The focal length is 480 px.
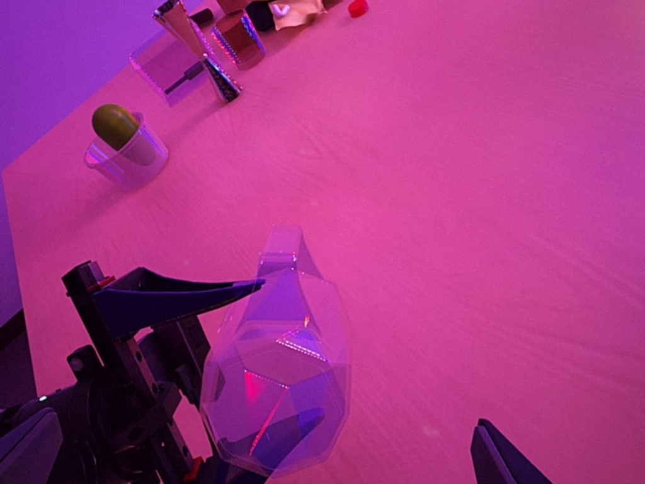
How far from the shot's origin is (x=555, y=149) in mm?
426

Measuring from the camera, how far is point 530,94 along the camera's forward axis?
0.479 meters

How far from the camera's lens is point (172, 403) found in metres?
0.261

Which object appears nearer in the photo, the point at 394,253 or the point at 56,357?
the point at 394,253

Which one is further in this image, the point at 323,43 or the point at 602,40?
the point at 323,43

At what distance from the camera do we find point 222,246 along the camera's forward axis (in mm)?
560

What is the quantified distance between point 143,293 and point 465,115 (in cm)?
39.5

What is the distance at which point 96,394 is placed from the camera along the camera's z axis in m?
0.244

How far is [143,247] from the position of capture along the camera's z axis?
0.634 metres

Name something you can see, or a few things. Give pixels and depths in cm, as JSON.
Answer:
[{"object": "clear tub", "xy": [140, 159], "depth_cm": 71.0}, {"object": "tumbler", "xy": [234, 30], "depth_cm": 76.0}, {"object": "clear mug", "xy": [276, 372], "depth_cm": 20.1}, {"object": "metal jigger", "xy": [225, 89], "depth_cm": 76.0}]

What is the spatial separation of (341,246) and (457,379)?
7.00 inches

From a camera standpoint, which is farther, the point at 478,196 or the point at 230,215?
the point at 230,215

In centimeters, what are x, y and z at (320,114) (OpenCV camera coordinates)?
(-0.2, -16.7, 63.1)

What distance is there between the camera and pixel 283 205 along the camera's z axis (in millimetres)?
553

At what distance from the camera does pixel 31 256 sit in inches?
30.21

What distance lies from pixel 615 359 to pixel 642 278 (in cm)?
6.3

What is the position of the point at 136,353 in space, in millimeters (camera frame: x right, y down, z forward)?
(-100, 60, 259)

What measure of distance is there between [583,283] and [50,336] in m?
0.602
